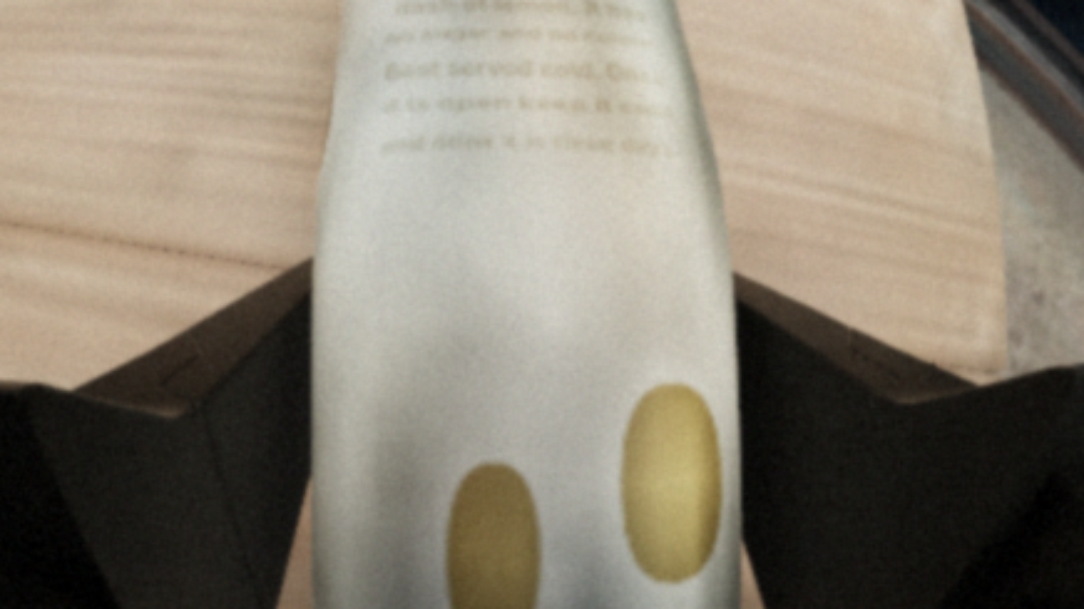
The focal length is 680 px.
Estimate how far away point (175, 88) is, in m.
0.183
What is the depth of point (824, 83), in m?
0.183
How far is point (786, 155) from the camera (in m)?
0.177
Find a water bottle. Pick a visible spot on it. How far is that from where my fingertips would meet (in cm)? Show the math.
Where the fingertips would meet: pixel (496, 287), depth ≈ 10.9 cm
Water bottle: pixel (520, 215), depth ≈ 7.6 cm
Forward = object depth - fingertip depth = 7.6 - 10.9 = -3.3 cm
Right of the fingertips ≈ 0.0 cm
Down from the fingertips ≈ -0.9 cm
Distance = √(forward² + right² + down²) = √((-3.3)² + 0.0² + (-0.9)²) = 3.4 cm
